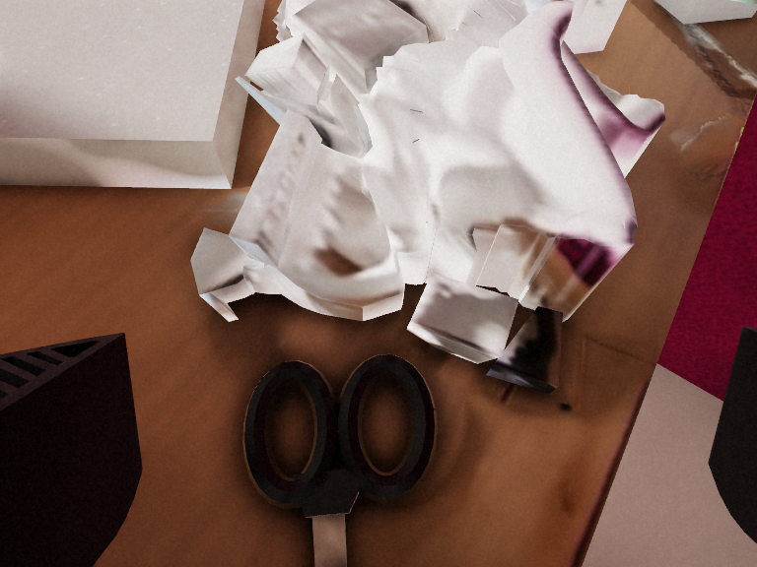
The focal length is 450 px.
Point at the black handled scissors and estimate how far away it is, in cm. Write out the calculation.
Pixel: (333, 441)
Edges: (274, 504), (405, 359)
Apparent size = sqrt((405 - 274)**2 + (504 - 359)**2) = 195 px
Real size ~ 6.2 cm
Depth = focal length * real size / apparent size = 450 * 6.2 / 195 = 14.3 cm
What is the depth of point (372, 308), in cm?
17.1
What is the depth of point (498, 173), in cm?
15.2
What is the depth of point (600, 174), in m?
0.133
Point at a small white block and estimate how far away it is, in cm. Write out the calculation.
Pixel: (447, 307)
Edges: (417, 306), (508, 334)
Apparent size = sqrt((508 - 417)**2 + (334 - 306)**2) = 95 px
Real size ~ 3.4 cm
Depth = focal length * real size / apparent size = 450 * 3.4 / 95 = 16.1 cm
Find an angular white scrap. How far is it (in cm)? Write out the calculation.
Pixel: (270, 198)
Edges: (255, 179), (302, 196)
Apparent size = sqrt((302 - 255)**2 + (196 - 179)**2) = 50 px
Real size ~ 1.9 cm
Depth = focal length * real size / apparent size = 450 * 1.9 / 50 = 17.1 cm
